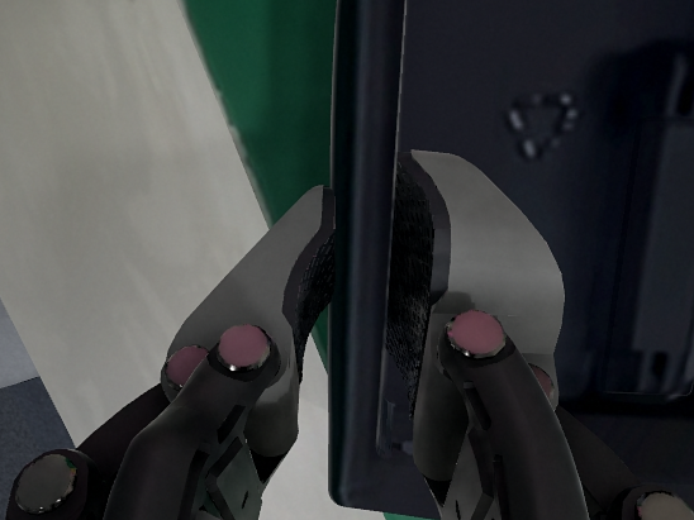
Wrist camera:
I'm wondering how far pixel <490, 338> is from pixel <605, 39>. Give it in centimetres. Around 9.1 cm
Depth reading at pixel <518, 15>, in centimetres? Around 13.2 cm
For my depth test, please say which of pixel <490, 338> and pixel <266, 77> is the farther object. Pixel <266, 77>
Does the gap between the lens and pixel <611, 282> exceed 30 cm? Nope
